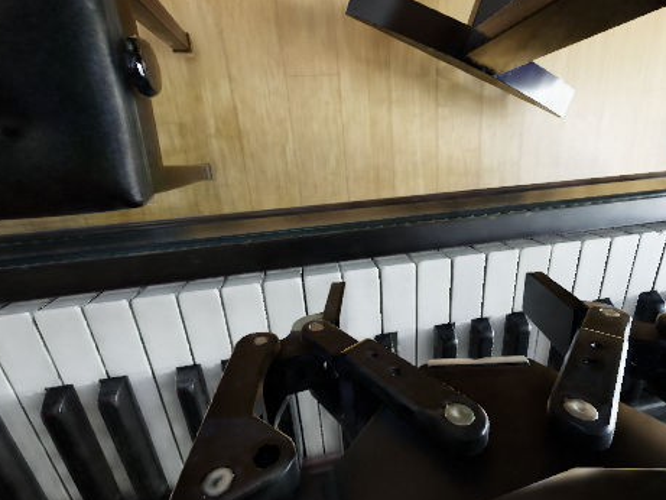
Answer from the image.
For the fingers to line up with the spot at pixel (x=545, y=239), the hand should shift 9.6cm right.
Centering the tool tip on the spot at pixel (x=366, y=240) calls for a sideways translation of 3.3cm left.
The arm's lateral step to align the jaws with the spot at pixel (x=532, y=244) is 8.1cm right.
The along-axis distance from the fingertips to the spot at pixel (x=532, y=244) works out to 5.6cm.
